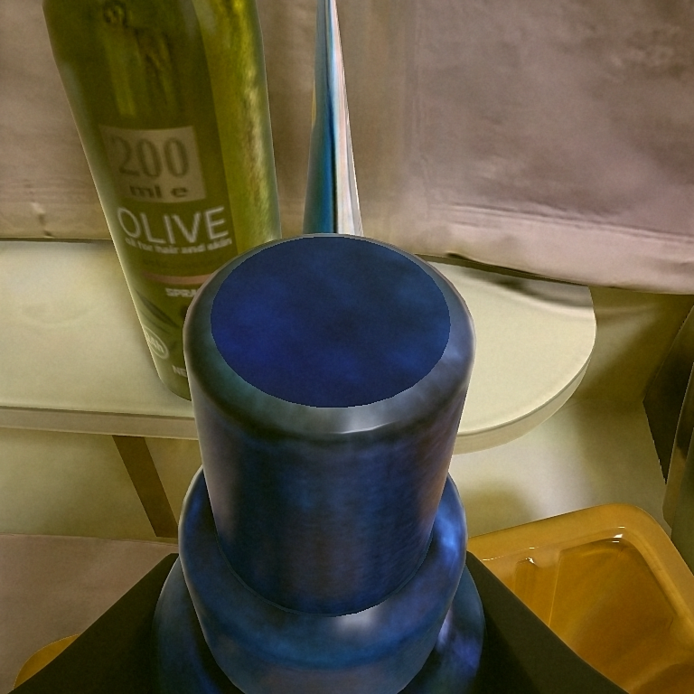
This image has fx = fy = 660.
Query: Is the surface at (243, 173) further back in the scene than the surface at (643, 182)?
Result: No.
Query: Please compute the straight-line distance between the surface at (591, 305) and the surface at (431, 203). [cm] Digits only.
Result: 7.3
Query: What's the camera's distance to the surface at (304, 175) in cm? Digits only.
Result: 24.1
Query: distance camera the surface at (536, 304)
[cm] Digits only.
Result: 25.2
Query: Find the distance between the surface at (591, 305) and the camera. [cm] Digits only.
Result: 25.1
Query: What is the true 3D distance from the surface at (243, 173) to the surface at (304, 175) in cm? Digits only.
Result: 8.1
